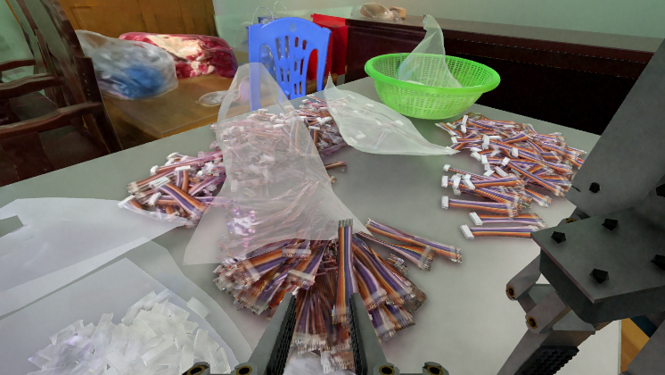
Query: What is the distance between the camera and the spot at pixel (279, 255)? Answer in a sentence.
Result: The camera's distance to the spot at pixel (279, 255) comes out to 27.2 cm.
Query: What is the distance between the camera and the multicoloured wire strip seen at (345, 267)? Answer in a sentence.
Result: The camera's distance to the multicoloured wire strip seen at (345, 267) comes out to 25.1 cm.
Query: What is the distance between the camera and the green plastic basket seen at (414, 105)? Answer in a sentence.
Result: The camera's distance to the green plastic basket seen at (414, 105) comes out to 60.7 cm.
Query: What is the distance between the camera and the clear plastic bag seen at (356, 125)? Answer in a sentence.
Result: The camera's distance to the clear plastic bag seen at (356, 125) comes out to 45.1 cm.
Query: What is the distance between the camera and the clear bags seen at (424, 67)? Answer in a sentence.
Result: The camera's distance to the clear bags seen at (424, 67) comes out to 61.4 cm.
